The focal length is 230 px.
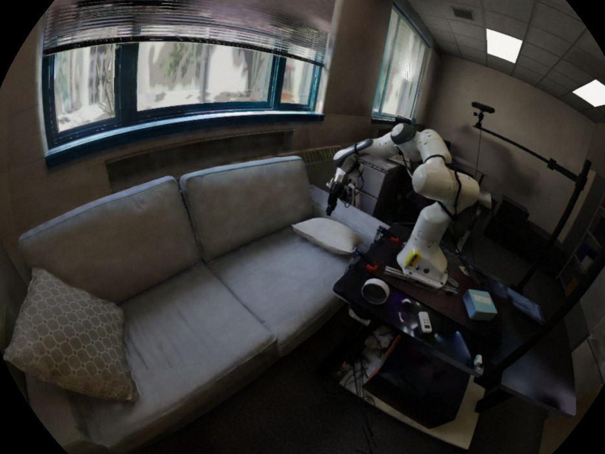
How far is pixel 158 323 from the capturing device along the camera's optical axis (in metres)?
0.831

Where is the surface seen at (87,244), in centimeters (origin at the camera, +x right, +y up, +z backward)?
(-93.8, -8.5, -70.2)

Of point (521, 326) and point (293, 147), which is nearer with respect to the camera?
point (521, 326)

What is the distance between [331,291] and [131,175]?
4.541 feet

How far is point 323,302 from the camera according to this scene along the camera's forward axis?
110.1cm

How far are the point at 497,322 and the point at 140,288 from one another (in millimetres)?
1588

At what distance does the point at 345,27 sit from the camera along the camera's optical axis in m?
1.591

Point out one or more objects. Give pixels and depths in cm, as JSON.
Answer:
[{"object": "small white pillow", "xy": [315, 230], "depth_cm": 140.0}, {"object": "grey patterned pillow", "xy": [91, 330], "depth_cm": 52.7}, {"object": "sofa back cushion", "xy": [105, 255], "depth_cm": 77.7}, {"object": "sofa seat cushion", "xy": [199, 333], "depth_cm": 83.3}]

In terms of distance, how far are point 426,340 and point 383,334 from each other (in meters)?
0.721

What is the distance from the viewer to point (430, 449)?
27.61 inches

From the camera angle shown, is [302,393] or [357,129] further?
[357,129]

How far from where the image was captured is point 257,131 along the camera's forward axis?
1618mm

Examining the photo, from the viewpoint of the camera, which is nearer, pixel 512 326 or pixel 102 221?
pixel 512 326

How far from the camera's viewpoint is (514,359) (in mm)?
381

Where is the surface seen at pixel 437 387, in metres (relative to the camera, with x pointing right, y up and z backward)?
(0.621, -0.760, -0.770)

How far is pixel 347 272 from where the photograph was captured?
2.630 ft

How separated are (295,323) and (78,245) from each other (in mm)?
1040

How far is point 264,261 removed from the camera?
1.276 m
